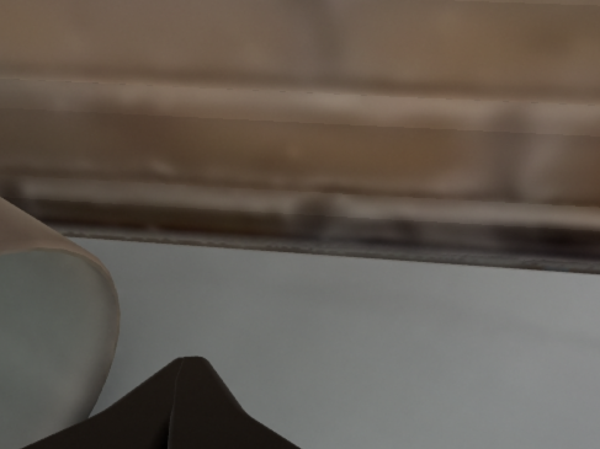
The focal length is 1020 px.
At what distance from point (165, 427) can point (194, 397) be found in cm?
1.1

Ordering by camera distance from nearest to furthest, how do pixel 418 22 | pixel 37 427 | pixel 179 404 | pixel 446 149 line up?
1. pixel 179 404
2. pixel 418 22
3. pixel 37 427
4. pixel 446 149

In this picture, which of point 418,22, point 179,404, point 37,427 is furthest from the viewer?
point 37,427

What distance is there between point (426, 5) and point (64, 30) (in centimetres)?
11.2

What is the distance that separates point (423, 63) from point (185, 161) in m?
0.100

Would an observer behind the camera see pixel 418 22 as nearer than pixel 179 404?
No

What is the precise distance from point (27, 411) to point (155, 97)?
113 millimetres

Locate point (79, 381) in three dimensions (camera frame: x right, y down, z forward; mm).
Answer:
(-69, 49, 318)

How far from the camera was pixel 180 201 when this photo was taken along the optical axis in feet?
1.308

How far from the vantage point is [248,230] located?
41.2 centimetres

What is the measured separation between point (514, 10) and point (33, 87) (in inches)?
6.38

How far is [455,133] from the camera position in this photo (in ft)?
1.145

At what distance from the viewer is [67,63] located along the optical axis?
33.2 cm

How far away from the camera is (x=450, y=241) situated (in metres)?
0.408

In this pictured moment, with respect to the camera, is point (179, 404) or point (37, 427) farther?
point (37, 427)

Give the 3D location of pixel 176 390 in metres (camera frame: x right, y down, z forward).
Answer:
(-0.013, 0.018, 0.110)

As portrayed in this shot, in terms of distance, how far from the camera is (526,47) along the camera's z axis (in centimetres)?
31.1

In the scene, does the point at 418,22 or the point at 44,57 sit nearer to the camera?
the point at 418,22

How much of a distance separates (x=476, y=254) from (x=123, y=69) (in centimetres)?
16.5

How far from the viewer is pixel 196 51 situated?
322 mm

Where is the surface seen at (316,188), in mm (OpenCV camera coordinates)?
(6, -13, 383)

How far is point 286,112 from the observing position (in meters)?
0.348

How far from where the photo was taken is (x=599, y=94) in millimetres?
327
